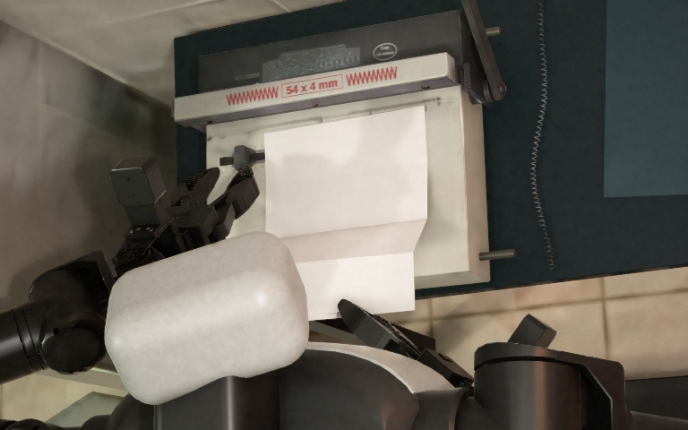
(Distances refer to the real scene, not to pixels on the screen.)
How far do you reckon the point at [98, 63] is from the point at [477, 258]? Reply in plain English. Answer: Approximately 2.4 ft.
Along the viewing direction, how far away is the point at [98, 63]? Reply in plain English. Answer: It's about 7.2 ft away.
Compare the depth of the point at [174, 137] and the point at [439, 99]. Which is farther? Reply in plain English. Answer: Farther: the point at [174, 137]
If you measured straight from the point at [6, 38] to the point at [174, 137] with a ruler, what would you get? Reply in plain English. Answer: Best guess: 1.5 ft.
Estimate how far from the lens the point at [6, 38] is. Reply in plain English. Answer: It's 6.7 ft away.
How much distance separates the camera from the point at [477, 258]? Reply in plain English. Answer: Close to 5.8 ft.
